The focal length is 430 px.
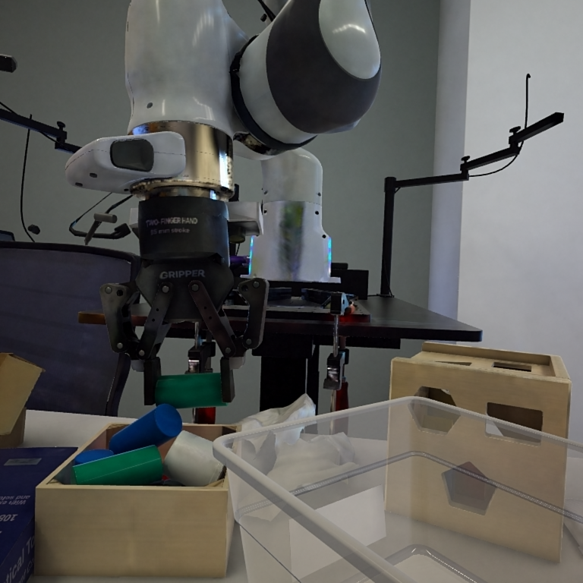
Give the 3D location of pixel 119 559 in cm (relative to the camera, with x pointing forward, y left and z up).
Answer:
(30.0, 11.9, -18.7)

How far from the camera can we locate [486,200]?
154.5 centimetres

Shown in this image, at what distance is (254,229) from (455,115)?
152.8 cm

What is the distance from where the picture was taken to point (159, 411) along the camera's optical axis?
1.167 ft

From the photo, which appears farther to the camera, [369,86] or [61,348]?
[61,348]

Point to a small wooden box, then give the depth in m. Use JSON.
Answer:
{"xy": [152, 539], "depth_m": 0.301}

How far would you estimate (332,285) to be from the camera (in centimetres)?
129.5

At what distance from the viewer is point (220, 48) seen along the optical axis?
0.355 meters

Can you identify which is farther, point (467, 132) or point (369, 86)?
point (467, 132)

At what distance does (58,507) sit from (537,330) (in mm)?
1620

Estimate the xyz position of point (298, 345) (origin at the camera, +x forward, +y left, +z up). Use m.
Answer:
(0.687, -0.011, -0.086)

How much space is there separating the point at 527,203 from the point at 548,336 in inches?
18.80

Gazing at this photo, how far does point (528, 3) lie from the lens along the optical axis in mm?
1511

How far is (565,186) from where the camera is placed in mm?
1517

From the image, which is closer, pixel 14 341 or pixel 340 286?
pixel 14 341

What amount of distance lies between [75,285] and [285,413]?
0.595 meters

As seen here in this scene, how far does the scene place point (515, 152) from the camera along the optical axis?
1104mm

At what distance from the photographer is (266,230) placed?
77.3 centimetres
